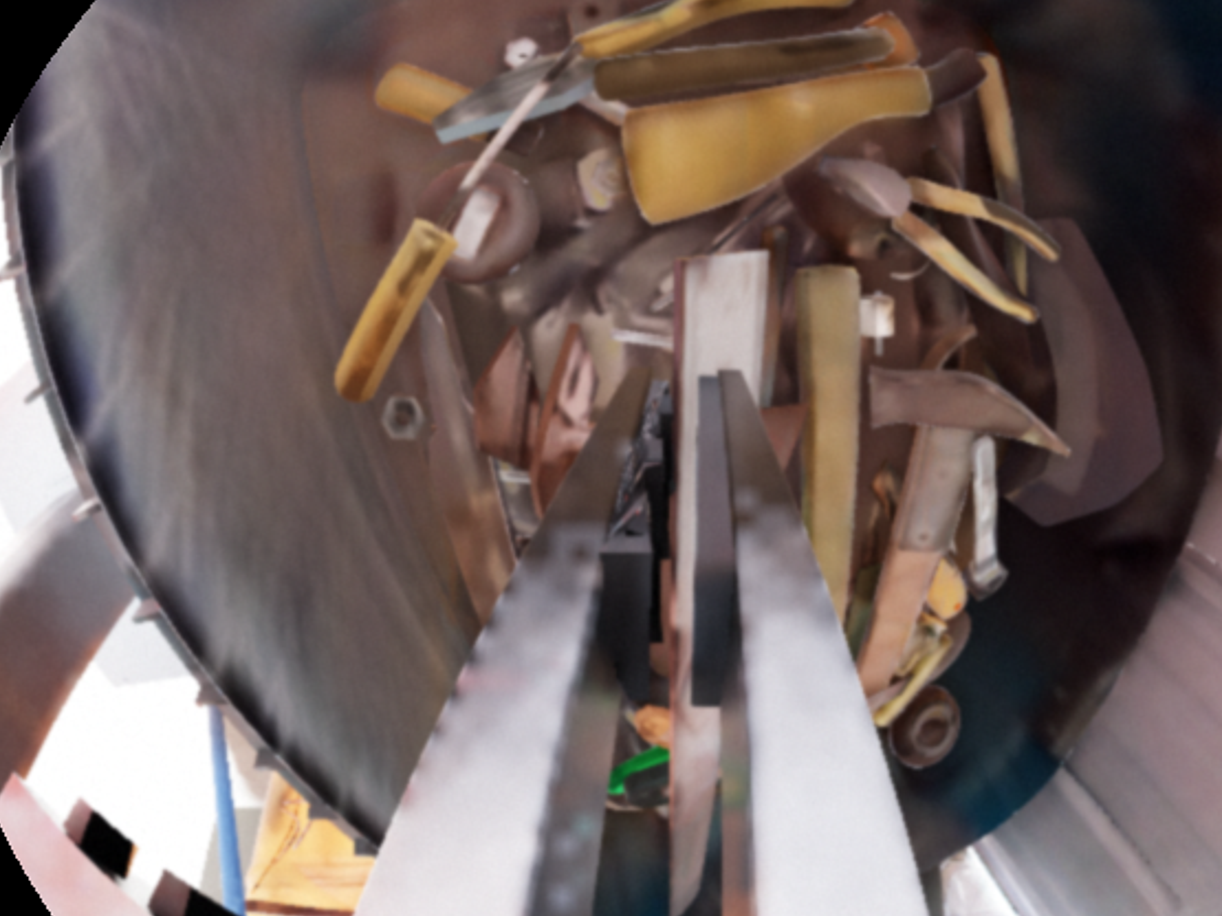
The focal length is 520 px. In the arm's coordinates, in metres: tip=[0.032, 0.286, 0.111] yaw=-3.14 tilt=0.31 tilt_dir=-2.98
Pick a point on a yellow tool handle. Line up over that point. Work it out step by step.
Yellow tool handle: at (679, 166)
Spot straight below the gripper: (593, 315)
Error right in the picture ≈ 0.028 m
Error up in the picture ≈ 0.056 m
Picture right, in the arm's axes = (cos(yaw), sin(yaw)) = (cos(-3.14), sin(-3.14)) = (-1.000, -0.002)
Picture up, in the arm's axes = (-sin(yaw), cos(yaw)) = (0.002, -1.000)
Move = error right × picture right + error up × picture up = 0.028 × (-1.000, -0.002) + 0.056 × (0.002, -1.000) = (-0.028, -0.056) m
New position = tip + move = (0.032, 0.286) + (-0.028, -0.056) = (0.004, 0.230) m
Distance to move = √((-0.028)² + (-0.056)²) = 0.063 m
Lined up already (within 0.02 m)? 0.063 ≥ 0.02, so no
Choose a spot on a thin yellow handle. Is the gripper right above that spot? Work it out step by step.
Thin yellow handle: at (991, 106)
Spot straight below the gripper: (593, 315)
Error right in the picture ≈ 0.191 m
Error up in the picture ≈ 0.118 m
Picture right, in the arm's axes = (cos(yaw), sin(yaw)) = (cos(-3.14), sin(-3.14)) = (-1.000, -0.002)
Picture up, in the arm's axes = (-sin(yaw), cos(yaw)) = (0.002, -1.000)
Move = error right × picture right + error up × picture up = 0.191 × (-1.000, -0.002) + 0.118 × (0.002, -1.000) = (-0.191, -0.118) m
New position = tip + move = (0.032, 0.286) + (-0.191, -0.118) = (-0.159, 0.168) m
Distance to move = √((-0.191)² + (-0.118)²) = 0.225 m
Lined up (within 0.02 m)? 0.225 ≥ 0.02, so no
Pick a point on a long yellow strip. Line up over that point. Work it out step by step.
Long yellow strip: at (837, 322)
Spot straight below the gripper: (593, 315)
Error right in the picture ≈ 0.101 m
Error up in the picture ≈ -0.002 m
Picture right, in the arm's axes = (cos(yaw), sin(yaw)) = (cos(-3.14), sin(-3.14)) = (-1.000, -0.002)
Picture up, in the arm's axes = (-sin(yaw), cos(yaw)) = (0.002, -1.000)
Move = error right × picture right + error up × picture up = 0.101 × (-1.000, -0.002) + (-0.002) × (0.002, -1.000) = (-0.101, 0.002) m
New position = tip + move = (0.032, 0.286) + (-0.101, 0.002) = (-0.069, 0.288) m
Distance to move = √((-0.101)² + 0.002²) = 0.101 m
Lined up already (within 0.02 m)? 0.101 ≥ 0.02, so no
